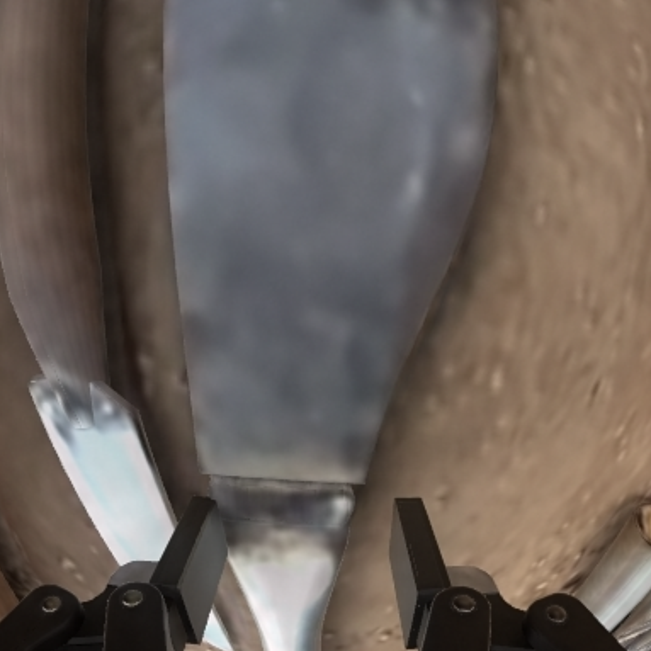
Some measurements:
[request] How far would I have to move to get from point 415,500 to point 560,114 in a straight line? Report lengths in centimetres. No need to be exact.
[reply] 11cm
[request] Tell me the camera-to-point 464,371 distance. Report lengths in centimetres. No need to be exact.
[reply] 11cm
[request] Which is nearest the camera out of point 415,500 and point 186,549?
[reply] point 186,549
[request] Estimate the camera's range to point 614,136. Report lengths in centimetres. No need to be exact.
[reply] 8cm
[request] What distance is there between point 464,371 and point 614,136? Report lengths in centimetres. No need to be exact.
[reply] 8cm
